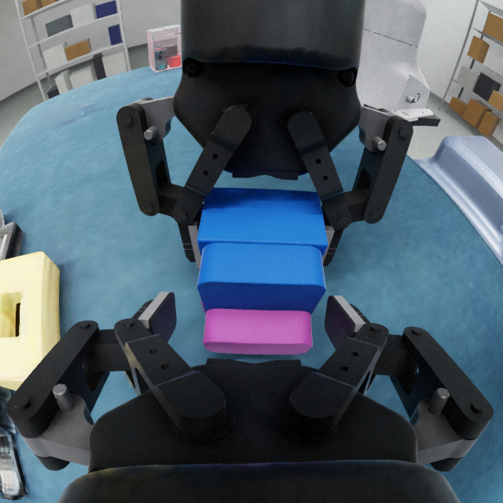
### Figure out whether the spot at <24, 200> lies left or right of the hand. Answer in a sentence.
That's left.

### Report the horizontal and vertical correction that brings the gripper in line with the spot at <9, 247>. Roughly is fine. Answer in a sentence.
Go 25 cm left and 3 cm up.

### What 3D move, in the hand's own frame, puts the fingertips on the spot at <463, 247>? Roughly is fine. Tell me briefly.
Approximately 24 cm right, 2 cm up and 9 cm forward.

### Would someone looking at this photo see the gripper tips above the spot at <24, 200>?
No.

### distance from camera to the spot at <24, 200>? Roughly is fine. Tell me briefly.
25 cm.

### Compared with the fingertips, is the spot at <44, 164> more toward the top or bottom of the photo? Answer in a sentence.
The spot at <44, 164> is nearer the top of the photo than the fingertips.

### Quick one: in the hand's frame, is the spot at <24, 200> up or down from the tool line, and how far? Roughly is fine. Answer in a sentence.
The spot at <24, 200> is 8 cm up.

